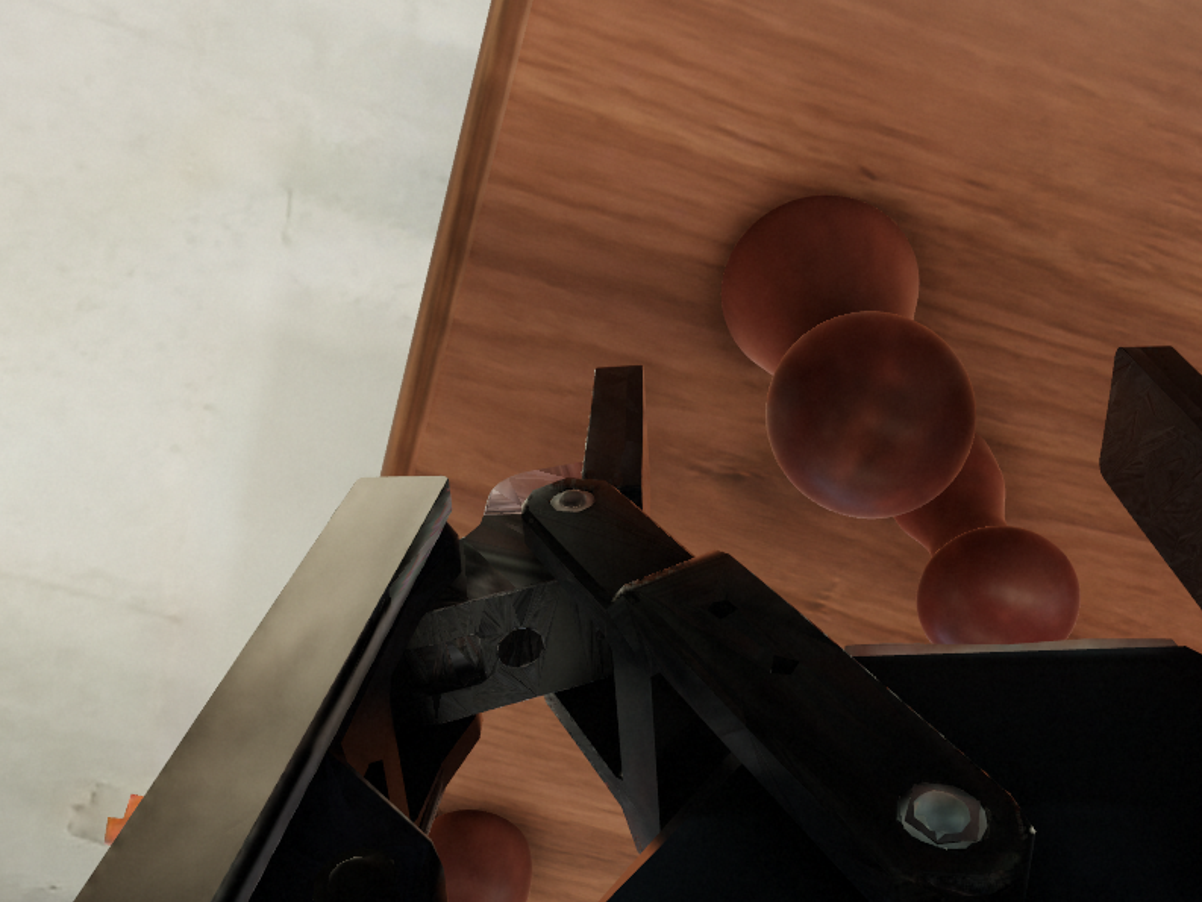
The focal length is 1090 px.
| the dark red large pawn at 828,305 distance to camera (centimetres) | 18 |
